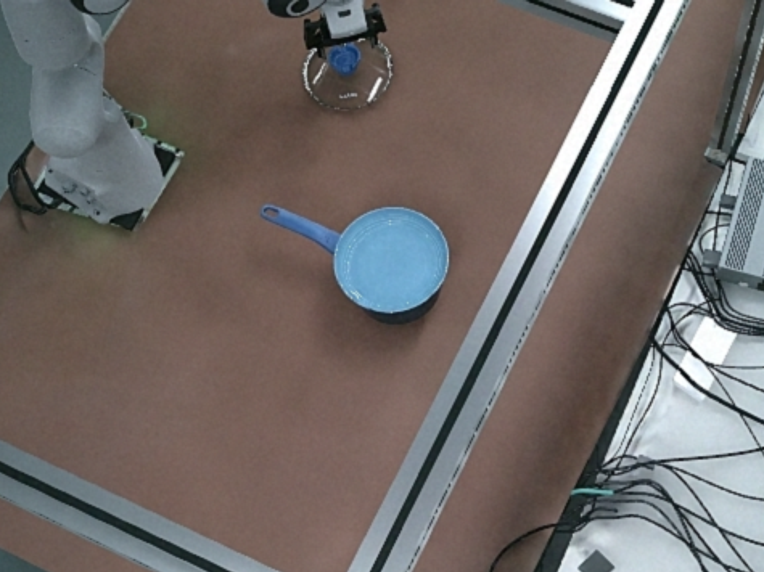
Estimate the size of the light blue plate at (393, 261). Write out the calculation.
Actual size ≈ 19.5 cm
Edge pixels: (352, 298), (431, 220)
Size in the image = √((431 − 352)² + (298 − 220)²) = 111 px
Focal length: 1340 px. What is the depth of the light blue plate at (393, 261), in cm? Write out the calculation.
Depth = focal length × actual size / size in the image = 1340 × 19.5 / 111 = 235.4 cm
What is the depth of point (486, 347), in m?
1.107
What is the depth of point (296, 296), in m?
2.407
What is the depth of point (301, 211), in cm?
246.4
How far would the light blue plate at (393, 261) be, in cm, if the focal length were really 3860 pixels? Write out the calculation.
Depth = focal length × actual size / size in the image = 3860 × 19.5 / 111 = 678.1 cm
